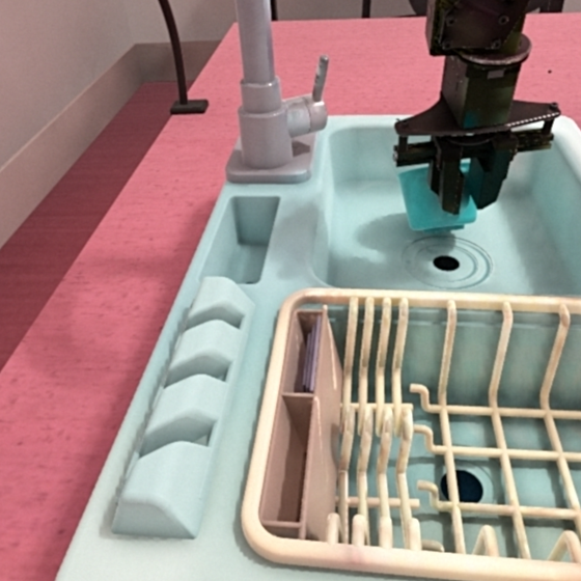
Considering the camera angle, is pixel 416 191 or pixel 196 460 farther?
pixel 416 191

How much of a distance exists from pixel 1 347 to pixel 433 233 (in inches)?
55.02

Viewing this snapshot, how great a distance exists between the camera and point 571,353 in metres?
0.288

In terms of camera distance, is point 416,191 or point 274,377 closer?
point 274,377

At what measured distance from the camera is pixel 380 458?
9.80 inches

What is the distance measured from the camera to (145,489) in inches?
7.71

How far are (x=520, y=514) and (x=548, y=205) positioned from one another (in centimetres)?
26.8

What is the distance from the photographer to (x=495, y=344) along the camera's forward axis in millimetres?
291

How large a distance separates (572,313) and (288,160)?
0.220m

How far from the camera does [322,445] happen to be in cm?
23.6

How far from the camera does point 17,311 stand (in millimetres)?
1624

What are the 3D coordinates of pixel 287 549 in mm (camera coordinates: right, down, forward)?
(-1, 87, 188)

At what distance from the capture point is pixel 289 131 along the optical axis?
397 millimetres

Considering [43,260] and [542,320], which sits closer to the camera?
[542,320]

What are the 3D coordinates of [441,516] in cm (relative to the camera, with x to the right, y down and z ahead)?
(7.1, 10.6, 26.1)

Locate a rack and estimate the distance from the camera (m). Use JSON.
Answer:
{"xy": [299, 516], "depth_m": 0.242}

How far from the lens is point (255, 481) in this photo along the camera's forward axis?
0.683ft

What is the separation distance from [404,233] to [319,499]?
27.8cm
